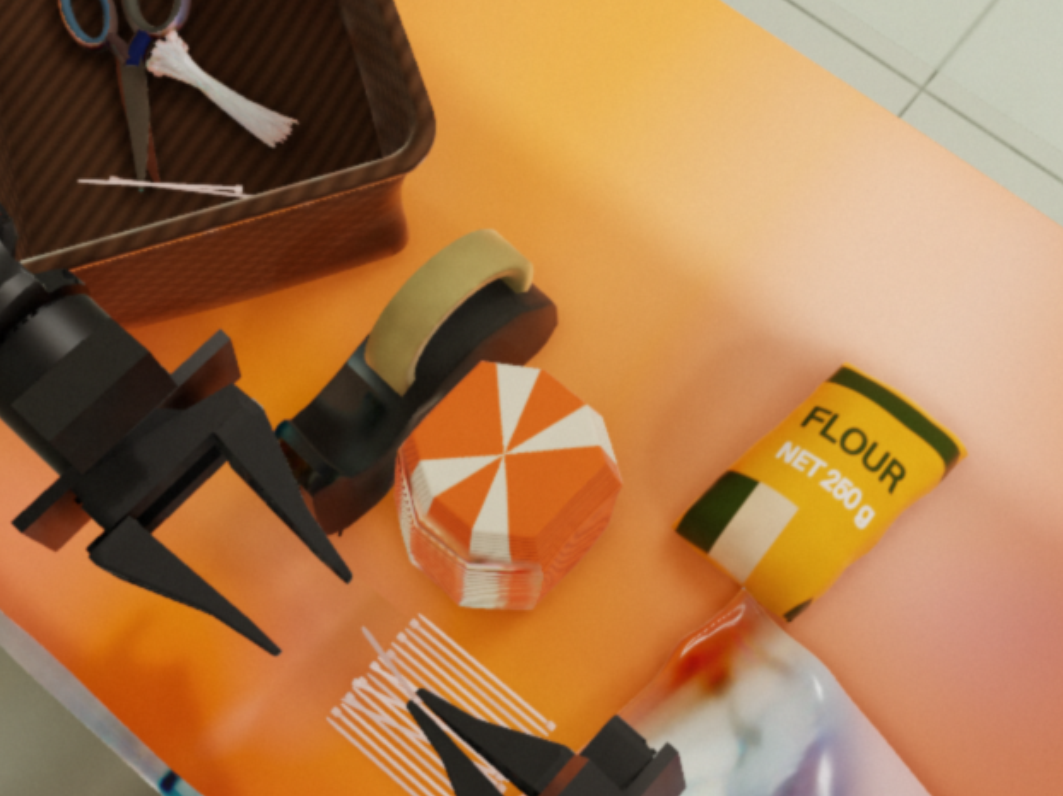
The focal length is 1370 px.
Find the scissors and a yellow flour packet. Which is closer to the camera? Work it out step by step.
Scissors: at (130, 91), depth ≈ 86.9 cm
Yellow flour packet: at (783, 501), depth ≈ 74.8 cm
Comparison: 74.8 < 86.9
Answer: yellow flour packet
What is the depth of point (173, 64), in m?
0.867
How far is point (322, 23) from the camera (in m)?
0.909
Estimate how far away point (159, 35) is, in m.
0.884
